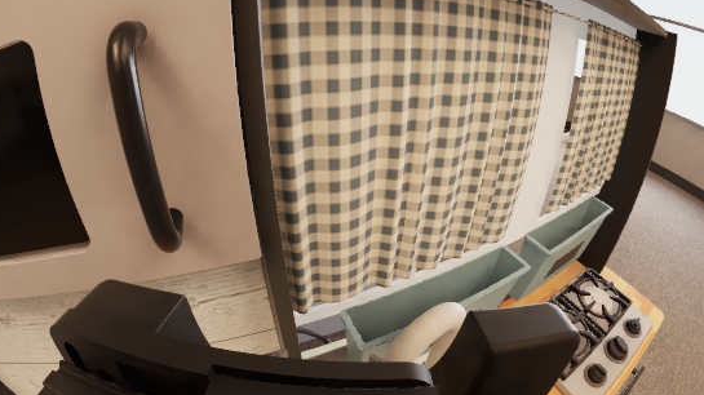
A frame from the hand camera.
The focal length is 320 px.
Along its own axes, the gripper should go toward the point at x=426, y=85 by 7 centimeters right and 12 centimeters up.
I need to move sideways to line up with the point at x=487, y=81, and the move is 13 centimeters right.
The hand-frame displacement from the fingertips to the point at x=344, y=72 is 1 centimeter right, 13 centimeters up and 10 centimeters forward.
